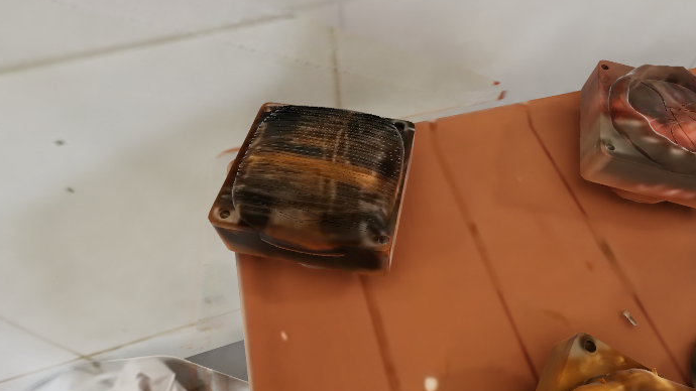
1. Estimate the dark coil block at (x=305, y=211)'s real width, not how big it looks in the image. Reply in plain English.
Edge to edge, the dark coil block at (x=305, y=211) spans 8.0 cm.
